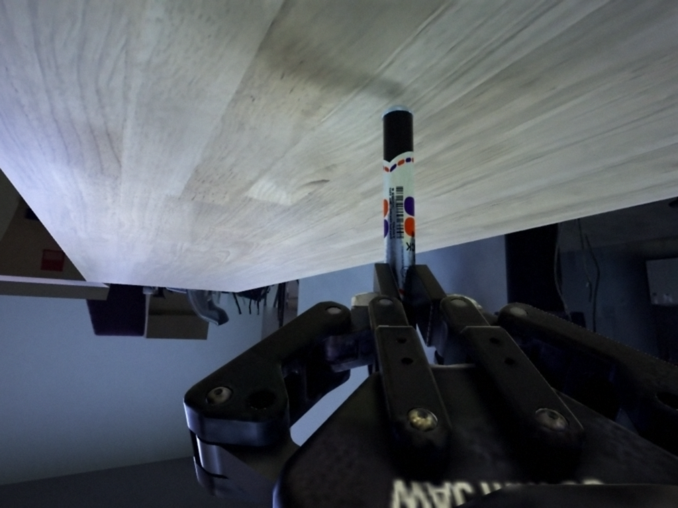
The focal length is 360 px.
As far as I can tell, the spot at pixel (493, 157) is 0.257 metres from the camera.
From the viewpoint, the spot at pixel (138, 61) is farther than the spot at pixel (500, 354) by approximately 0.081 metres.
From the spot at pixel (234, 482) to the spot at pixel (493, 157) it is 0.252 metres.
The real-world distance between the spot at pixel (500, 354) and the spot at pixel (238, 107) is approximately 0.187 metres.
The depth of the spot at pixel (238, 107) exceeds that of the spot at pixel (234, 482) by 0.125 metres.
As the crow flies, the spot at pixel (160, 40) to the spot at pixel (138, 61) is 0.021 metres.
Along the camera's viewing axis, the spot at pixel (62, 11) is 0.145 metres out.
The estimated depth of the spot at pixel (160, 40) from the camera is 0.159 metres.
